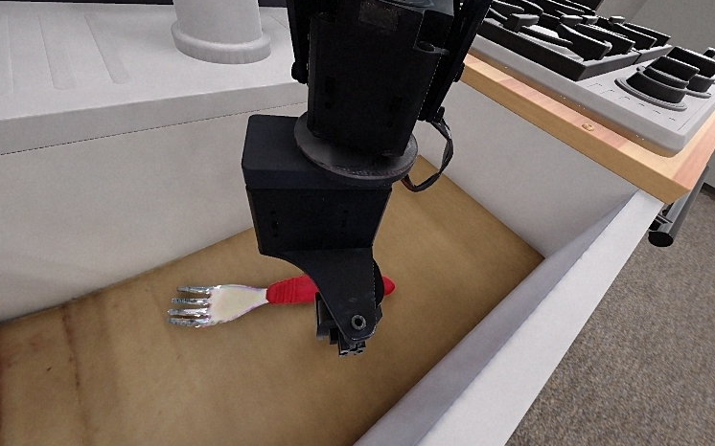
What distance separates the knob seen at column 661, row 73 from the camera?
Answer: 18.4 centimeters
Could you work out the distance between the knob seen at column 661, row 73 and the red handled fork seen at column 281, row 292?
Answer: 29.8 centimeters
Give the depth of the red handled fork seen at column 281, row 292 relative to the camera.
Answer: 16.2 centimeters
Estimate how far the spot at pixel column 322, row 165 lies from the spot at pixel column 130, row 157 in the physical scene.
Answer: 10.3 centimeters
Do you think the spot at pixel column 413, row 205 or the spot at pixel column 336, row 342 is closer to the camera?
Answer: the spot at pixel column 336, row 342
Which of the spot at pixel column 273, row 357 and the spot at pixel column 297, row 201 is at the front, depth-wise?
Answer: the spot at pixel column 297, row 201
How far is the spot at pixel column 699, row 227 away from the spot at pixel column 273, row 357?
Answer: 171.5 centimeters
